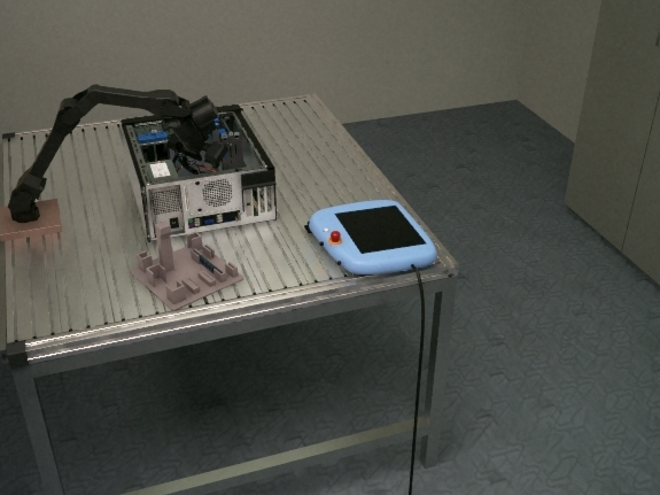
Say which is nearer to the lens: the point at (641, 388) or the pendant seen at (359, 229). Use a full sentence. For the point at (641, 388) versus the pendant seen at (359, 229), closer to the camera is the pendant seen at (359, 229).
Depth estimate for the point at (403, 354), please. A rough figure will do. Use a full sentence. From the viewpoint of this photo, the point at (403, 354) is 3.0 m away.
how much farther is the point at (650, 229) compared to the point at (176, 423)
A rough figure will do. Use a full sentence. Seen from the camera, the point at (650, 229) lies further off than the point at (176, 423) by about 0.6 m.
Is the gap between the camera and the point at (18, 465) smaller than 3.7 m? yes
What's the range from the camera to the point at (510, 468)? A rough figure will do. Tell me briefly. The depth of the point at (510, 468) is 2.5 m.
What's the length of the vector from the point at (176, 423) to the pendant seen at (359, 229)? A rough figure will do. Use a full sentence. A string stretched from the point at (176, 423) to the pendant seen at (359, 229) would measure 1.0 m.
